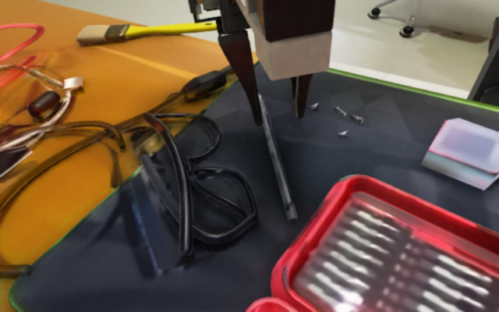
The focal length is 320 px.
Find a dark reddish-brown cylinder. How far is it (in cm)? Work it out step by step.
Pixel: (47, 101)
Opposite edges: (30, 115), (59, 94)
Span in pixels = √((59 - 30)² + (115 - 94)²) = 36 px
Actual span ≈ 3.4 cm
Depth = focal length · actual span / span in pixels = 320 · 3.4 / 36 = 30.2 cm
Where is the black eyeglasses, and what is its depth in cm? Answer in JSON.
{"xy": [185, 215], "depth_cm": 20.4}
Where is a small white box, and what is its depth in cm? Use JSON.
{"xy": [469, 147], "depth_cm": 23.1}
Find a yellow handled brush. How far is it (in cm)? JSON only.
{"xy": [90, 33], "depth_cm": 43.6}
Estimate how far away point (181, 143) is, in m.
0.279
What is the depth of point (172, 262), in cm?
20.1
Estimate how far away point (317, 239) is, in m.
0.192
